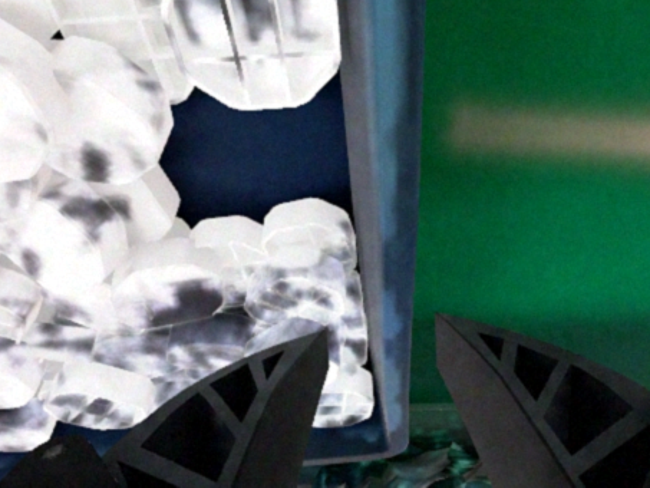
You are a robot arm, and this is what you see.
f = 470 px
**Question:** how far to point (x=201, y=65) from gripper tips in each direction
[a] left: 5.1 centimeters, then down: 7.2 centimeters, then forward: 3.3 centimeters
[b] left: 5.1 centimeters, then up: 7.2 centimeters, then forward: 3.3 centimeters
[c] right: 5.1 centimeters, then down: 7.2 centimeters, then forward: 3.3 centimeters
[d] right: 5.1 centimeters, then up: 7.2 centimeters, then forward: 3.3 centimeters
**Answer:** [b]

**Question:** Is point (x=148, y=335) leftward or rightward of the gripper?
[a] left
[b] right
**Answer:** [a]

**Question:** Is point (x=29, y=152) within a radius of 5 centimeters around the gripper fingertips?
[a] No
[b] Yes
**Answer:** [a]

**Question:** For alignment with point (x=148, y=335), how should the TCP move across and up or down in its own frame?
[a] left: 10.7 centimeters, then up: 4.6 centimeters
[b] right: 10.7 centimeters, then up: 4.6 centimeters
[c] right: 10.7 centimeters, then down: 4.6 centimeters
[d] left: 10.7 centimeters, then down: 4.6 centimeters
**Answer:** [d]

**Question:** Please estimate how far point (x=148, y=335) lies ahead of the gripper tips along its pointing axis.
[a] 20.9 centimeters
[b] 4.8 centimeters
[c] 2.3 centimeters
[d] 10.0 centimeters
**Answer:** [d]

